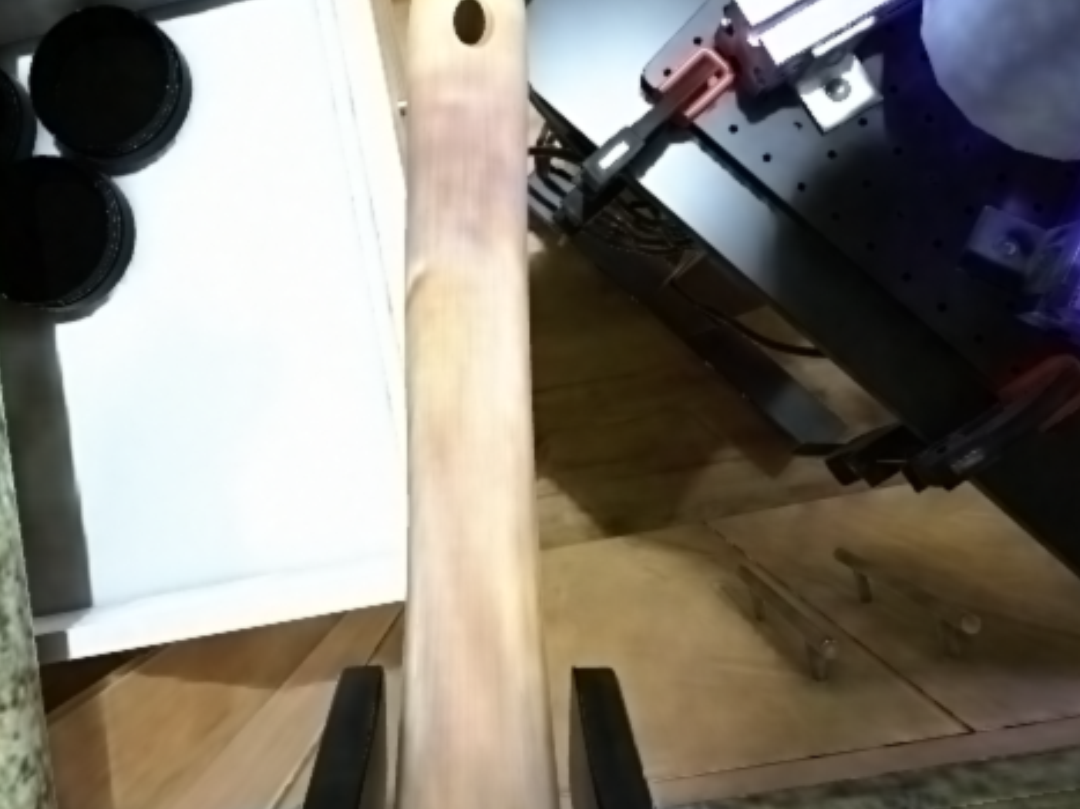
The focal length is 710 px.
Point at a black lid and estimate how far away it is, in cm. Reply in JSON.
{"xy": [105, 63], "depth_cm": 46.8}
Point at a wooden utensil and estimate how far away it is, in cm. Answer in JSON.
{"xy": [475, 449], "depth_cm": 11.4}
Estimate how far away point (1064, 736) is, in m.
0.36
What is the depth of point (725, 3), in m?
0.41
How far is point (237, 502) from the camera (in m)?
0.44
